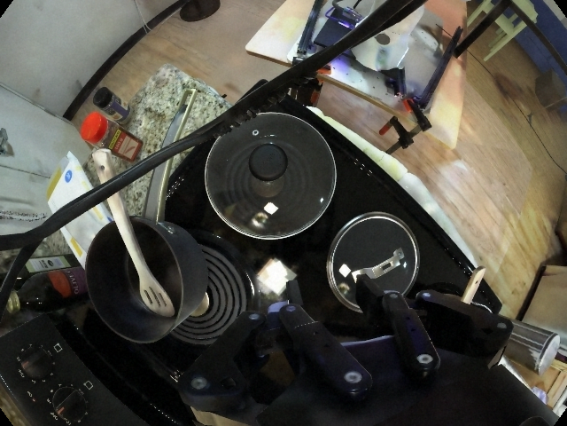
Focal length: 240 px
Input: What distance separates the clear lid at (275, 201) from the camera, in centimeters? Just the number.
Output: 33.7
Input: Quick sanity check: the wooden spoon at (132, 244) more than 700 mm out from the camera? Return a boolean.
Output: False
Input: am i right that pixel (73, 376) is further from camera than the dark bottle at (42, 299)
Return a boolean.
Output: False
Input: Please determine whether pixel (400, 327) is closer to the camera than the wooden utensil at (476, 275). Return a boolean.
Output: True
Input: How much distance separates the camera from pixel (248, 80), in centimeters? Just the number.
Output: 135.2
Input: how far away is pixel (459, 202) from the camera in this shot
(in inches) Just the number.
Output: 51.8
